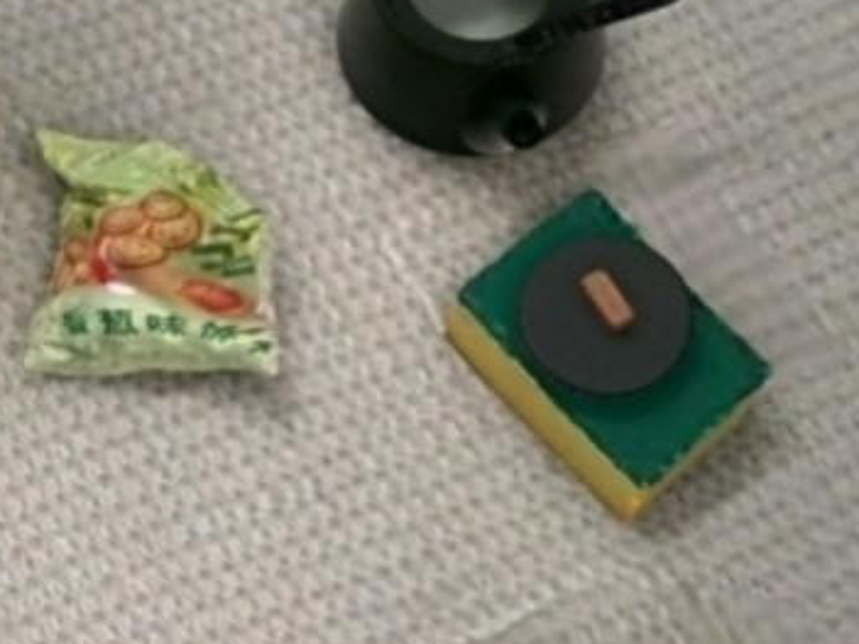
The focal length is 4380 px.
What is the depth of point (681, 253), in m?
1.519
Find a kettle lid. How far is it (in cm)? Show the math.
Pixel: (622, 307)
Edges: (545, 257), (665, 377)
Apparent size = sqrt((665 - 545)**2 + (377 - 257)**2) = 170 px
True size ~ 5.9 cm
Depth = focal length * true size / apparent size = 4380 * 5.9 / 170 = 152.0 cm
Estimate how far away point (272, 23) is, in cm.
156.1
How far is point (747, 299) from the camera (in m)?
1.512
